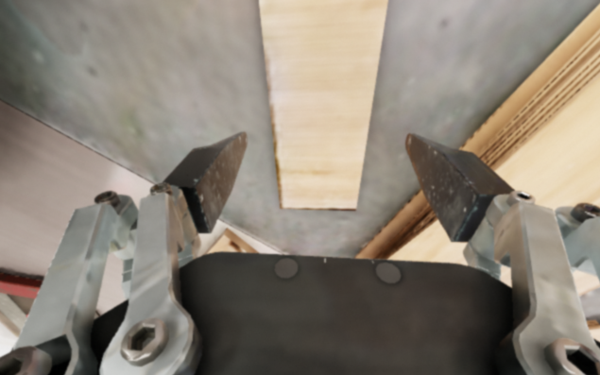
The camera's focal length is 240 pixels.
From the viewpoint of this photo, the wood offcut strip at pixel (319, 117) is 15.2 centimeters away.
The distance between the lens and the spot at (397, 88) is 14.2 centimeters.
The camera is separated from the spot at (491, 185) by 7.2 centimeters.
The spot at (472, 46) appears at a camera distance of 12.8 centimeters.
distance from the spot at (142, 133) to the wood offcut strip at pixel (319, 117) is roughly 12.5 centimeters
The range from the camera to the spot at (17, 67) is 14.8 centimeters.
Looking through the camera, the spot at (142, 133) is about 16.9 centimeters away.
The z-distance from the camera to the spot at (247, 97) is 15.1 centimeters.
